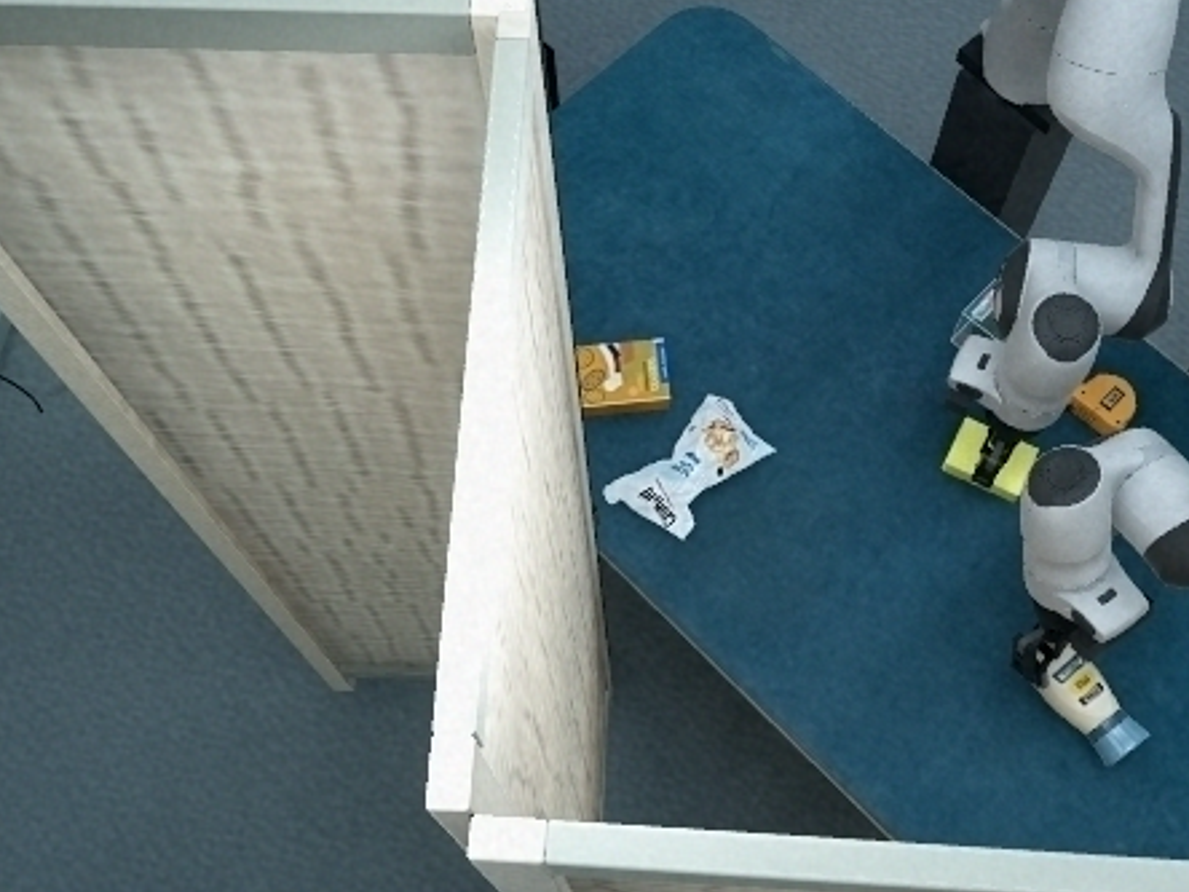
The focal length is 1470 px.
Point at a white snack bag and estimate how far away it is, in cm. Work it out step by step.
Pixel: (719, 446)
Edge pixels: (642, 513), (742, 420)
Size in pixels = sqrt((742 - 642)**2 + (513 - 420)**2) = 137 px
True size ~ 17.3 cm
Distance = focal length * true size / size in pixels = 1470 * 17.3 / 137 = 185.6 cm
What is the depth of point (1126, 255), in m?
1.565
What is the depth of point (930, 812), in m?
1.678
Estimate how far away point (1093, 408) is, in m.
1.829
